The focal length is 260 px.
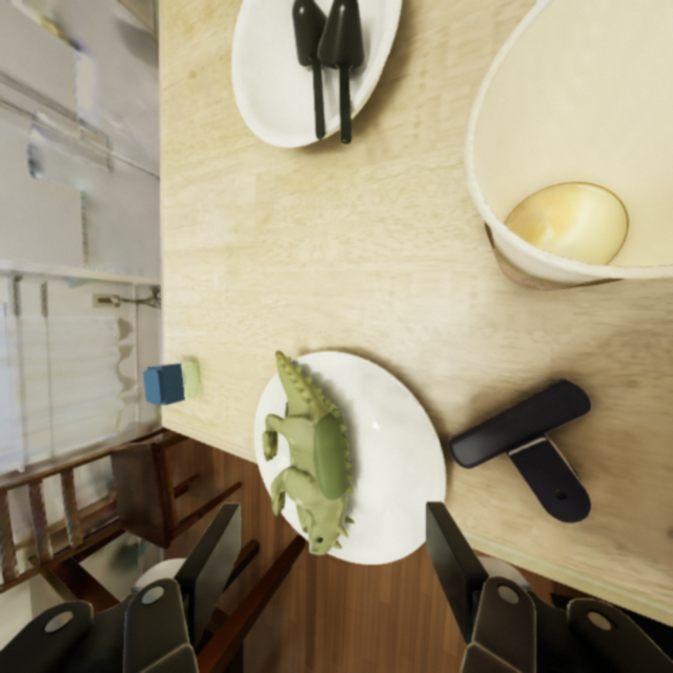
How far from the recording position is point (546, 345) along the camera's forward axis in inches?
6.51

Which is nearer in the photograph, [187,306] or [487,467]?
[487,467]

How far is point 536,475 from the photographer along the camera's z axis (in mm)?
151

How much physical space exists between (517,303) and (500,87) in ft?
0.404

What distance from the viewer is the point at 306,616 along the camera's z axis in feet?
4.670

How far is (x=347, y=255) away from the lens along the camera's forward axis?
22.1 cm

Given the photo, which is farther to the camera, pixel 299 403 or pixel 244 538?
pixel 244 538

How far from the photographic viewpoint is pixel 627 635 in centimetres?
6.0

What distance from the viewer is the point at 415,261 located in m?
0.197

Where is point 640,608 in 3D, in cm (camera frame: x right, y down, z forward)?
(18.0, 16.1, 15.5)

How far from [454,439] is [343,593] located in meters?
1.654

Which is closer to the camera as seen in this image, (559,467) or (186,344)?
(559,467)

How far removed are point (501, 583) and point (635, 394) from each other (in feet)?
0.489

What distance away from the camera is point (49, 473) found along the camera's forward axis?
3.725 feet

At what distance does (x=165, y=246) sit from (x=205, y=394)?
19.2cm

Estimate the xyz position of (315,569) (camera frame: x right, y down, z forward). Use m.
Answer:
(-0.107, 1.220, 1.374)

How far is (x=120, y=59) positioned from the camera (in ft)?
2.897
